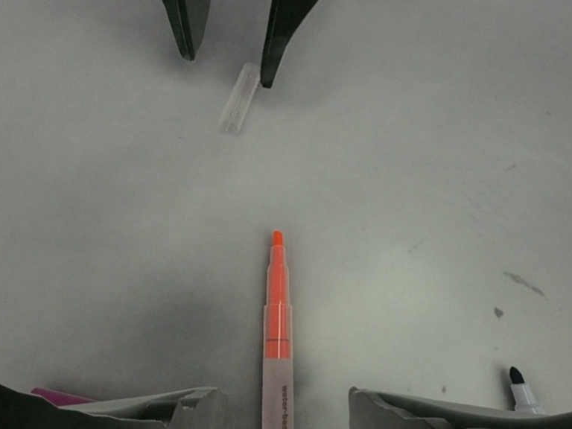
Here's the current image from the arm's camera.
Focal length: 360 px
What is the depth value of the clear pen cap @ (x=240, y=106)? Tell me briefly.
About 0.157 m.
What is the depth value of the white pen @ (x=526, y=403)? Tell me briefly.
About 0.115 m.
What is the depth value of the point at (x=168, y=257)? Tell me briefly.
About 0.138 m.
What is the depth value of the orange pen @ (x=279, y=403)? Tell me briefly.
About 0.110 m.
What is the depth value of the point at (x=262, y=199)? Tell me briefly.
About 0.149 m.
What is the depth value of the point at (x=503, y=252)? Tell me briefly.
About 0.143 m.
